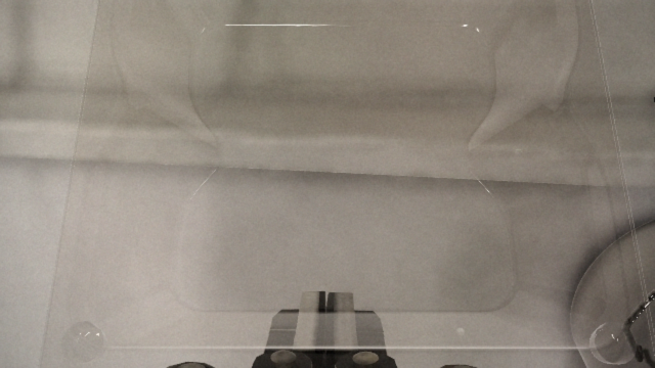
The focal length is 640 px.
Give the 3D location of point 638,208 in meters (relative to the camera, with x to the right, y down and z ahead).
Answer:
(0.118, 0.009, 0.245)

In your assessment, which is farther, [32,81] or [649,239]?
[649,239]

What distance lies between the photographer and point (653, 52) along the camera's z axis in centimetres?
21.1

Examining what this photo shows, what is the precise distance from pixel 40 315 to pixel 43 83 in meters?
0.108

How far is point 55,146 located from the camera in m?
0.197

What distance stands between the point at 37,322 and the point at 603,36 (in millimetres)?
245

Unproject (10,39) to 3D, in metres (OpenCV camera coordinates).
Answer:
(-0.103, -0.047, 0.209)

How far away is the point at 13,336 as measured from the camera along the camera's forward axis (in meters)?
0.275

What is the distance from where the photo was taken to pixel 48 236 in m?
0.251

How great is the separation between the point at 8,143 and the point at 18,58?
0.033 metres

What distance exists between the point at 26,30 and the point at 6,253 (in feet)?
0.312

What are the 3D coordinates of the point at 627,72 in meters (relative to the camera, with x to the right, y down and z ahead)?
(0.100, -0.037, 0.214)

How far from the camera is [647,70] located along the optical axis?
214 millimetres

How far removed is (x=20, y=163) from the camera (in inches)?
9.30

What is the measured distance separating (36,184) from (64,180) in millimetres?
11

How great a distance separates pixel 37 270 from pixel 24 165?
4.8 centimetres

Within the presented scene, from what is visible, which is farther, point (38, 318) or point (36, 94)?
point (38, 318)

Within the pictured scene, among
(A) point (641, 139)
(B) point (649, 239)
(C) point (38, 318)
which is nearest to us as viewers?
(A) point (641, 139)

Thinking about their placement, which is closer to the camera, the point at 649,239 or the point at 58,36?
the point at 58,36

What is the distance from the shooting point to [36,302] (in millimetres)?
266

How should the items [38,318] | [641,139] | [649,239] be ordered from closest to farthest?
[641,139], [649,239], [38,318]

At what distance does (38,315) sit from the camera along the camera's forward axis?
0.270 meters

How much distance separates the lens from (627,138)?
0.673 feet
